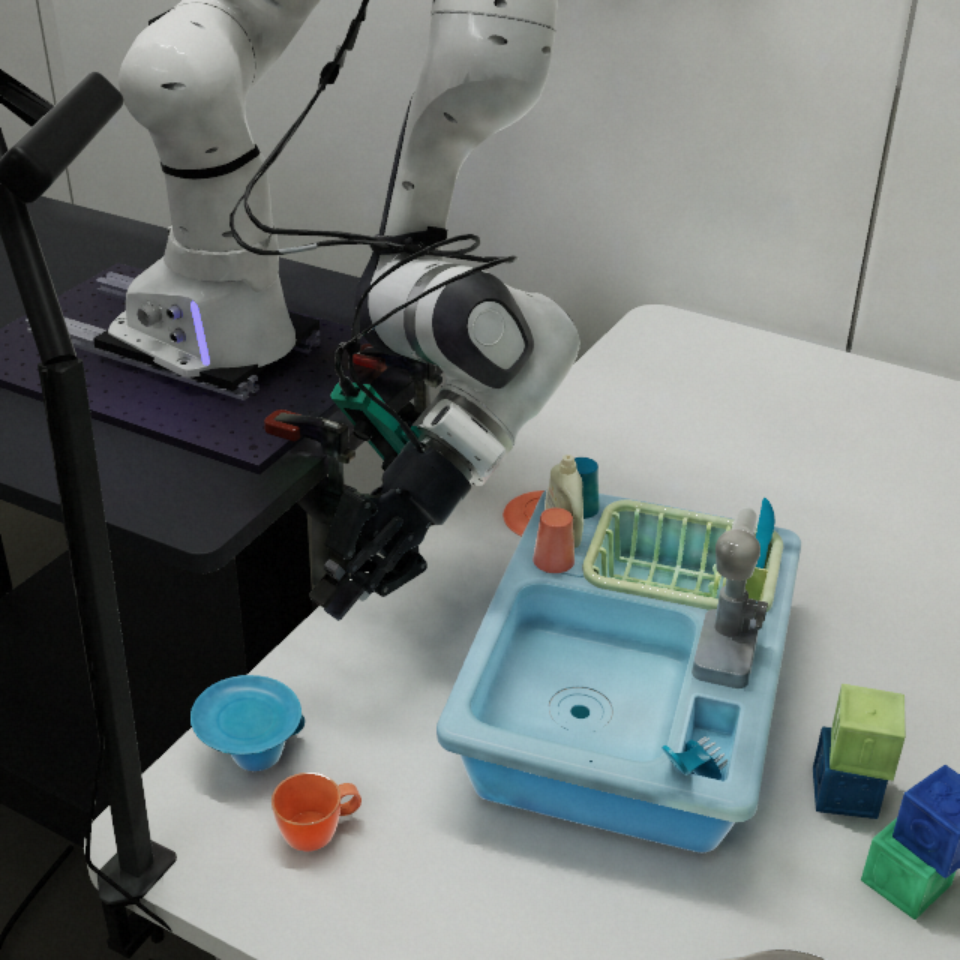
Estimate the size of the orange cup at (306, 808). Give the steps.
True span ≈ 6.1 cm
Edges: (283, 835), (332, 780)
Span in pixels = sqrt((332 - 283)^2 + (835 - 780)^2) = 74 px
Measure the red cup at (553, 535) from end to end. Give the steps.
True span ≈ 6.2 cm
Edges: (553, 508), (553, 572)
Span in pixels = 572 - 508 = 64 px
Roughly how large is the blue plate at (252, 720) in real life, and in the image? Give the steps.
True span ≈ 9.8 cm
Edges: (190, 714), (301, 714)
Span in pixels = 301 - 190 = 111 px
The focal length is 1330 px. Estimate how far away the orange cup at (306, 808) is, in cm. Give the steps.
Distance = focal length * true span / span in pixels = 1330 * 6.1 / 74 = 109.6 cm
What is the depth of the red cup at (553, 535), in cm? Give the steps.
Distance = focal length * true span / span in pixels = 1330 * 6.2 / 64 = 128.8 cm
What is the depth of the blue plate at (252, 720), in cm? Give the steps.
Distance = focal length * true span / span in pixels = 1330 * 9.8 / 111 = 117.4 cm
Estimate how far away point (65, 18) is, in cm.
231.6
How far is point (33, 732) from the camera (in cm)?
186.5
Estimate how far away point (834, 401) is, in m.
1.76
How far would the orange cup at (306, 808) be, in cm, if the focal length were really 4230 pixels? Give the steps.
Distance = focal length * true span / span in pixels = 4230 * 6.1 / 74 = 348.7 cm
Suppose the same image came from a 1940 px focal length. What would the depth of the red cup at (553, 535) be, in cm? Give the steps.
Distance = focal length * true span / span in pixels = 1940 * 6.2 / 64 = 187.9 cm
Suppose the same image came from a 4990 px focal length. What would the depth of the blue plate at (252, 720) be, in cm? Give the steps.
Distance = focal length * true span / span in pixels = 4990 * 9.8 / 111 = 440.6 cm
